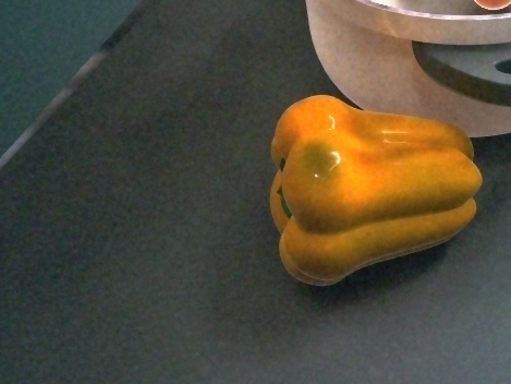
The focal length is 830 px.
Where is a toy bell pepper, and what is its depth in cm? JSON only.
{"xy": [355, 176], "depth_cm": 21.1}
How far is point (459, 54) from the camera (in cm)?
23.0
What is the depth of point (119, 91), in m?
0.305
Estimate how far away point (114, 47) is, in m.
0.322
